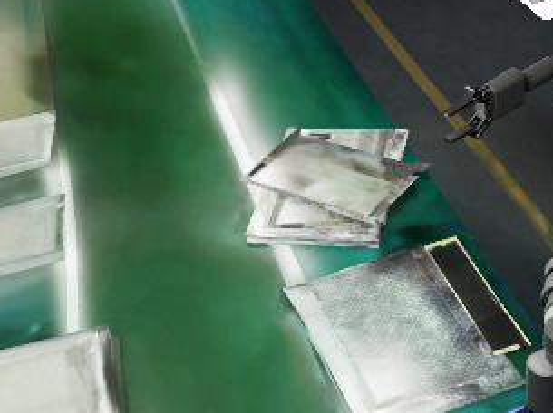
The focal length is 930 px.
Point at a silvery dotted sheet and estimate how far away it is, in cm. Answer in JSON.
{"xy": [359, 316], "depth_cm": 178.0}
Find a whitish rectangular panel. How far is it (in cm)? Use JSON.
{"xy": [345, 191], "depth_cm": 203.0}
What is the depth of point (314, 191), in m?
2.06
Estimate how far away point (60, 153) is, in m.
2.50
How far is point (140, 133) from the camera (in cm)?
247.8
